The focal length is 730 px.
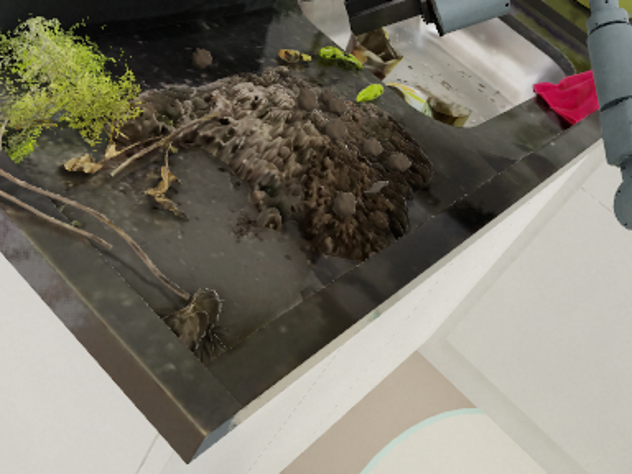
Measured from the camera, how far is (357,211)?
0.721m

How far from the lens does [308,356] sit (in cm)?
56.1

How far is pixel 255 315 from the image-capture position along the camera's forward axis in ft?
1.955

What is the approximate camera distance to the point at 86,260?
53.3cm

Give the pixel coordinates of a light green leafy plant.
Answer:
(63, 41)

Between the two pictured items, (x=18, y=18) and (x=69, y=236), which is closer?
(x=69, y=236)

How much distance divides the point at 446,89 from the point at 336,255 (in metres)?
0.764

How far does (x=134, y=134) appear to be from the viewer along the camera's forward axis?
68.3 cm

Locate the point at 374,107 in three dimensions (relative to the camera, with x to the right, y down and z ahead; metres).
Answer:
(0.072, -0.159, 0.902)

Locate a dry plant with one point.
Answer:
[51,195]

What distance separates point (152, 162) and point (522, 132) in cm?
59.9

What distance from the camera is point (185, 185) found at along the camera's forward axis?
0.670m

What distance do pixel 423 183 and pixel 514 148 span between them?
23.3 centimetres

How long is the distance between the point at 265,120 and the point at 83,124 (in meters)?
0.177

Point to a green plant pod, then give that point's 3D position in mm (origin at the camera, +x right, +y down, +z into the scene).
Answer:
[334, 55], at (25, -239, 963)

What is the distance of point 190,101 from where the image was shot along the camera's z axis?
0.731 m

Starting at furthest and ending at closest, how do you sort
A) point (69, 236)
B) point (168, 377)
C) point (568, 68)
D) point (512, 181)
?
point (568, 68) → point (512, 181) → point (69, 236) → point (168, 377)

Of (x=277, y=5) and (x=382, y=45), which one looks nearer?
(x=277, y=5)

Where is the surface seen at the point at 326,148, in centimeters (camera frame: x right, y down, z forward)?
(1.1, -8.9, 73.7)

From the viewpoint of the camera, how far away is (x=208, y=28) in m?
0.889
